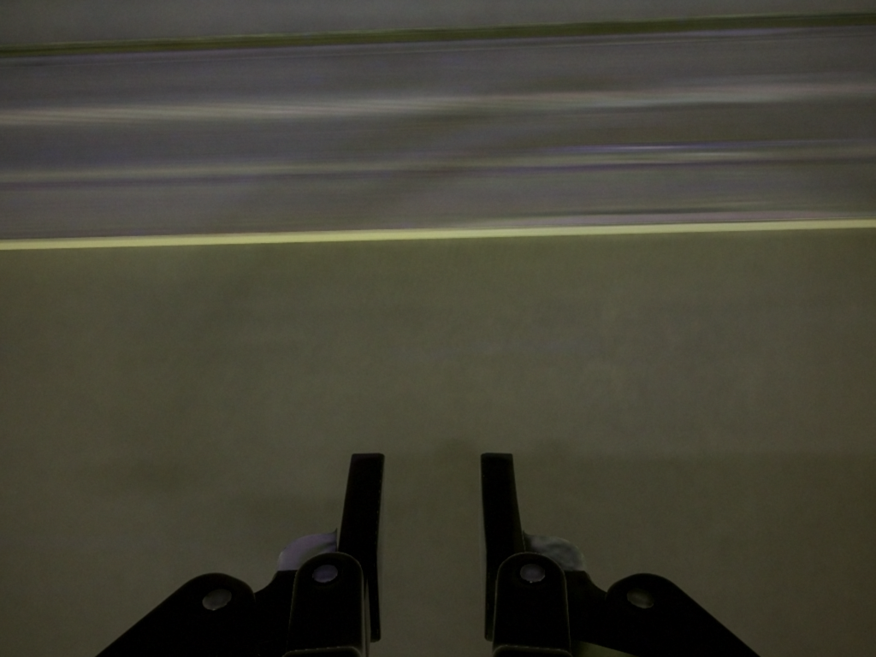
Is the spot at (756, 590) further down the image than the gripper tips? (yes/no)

Yes.

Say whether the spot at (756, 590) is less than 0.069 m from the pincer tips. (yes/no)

no

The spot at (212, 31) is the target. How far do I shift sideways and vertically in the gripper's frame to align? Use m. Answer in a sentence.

To center the spot at (212, 31) on the tool axis, the gripper moves 0.080 m to the left and 0.095 m up.

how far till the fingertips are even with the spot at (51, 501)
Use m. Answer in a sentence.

The spot at (51, 501) lies ahead of the gripper tips, along the gripper axis, by 0.081 m.

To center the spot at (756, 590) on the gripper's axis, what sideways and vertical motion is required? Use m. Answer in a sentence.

Aligning the claw with the spot at (756, 590) in the tool frame takes 0.111 m to the right and 0.082 m down.

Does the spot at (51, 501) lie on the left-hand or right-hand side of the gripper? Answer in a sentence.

Measured against the claw, the spot at (51, 501) lies left.

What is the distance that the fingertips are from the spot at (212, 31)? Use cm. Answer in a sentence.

Measured at the fingertips, my distance to the spot at (212, 31) is 19.2 cm.

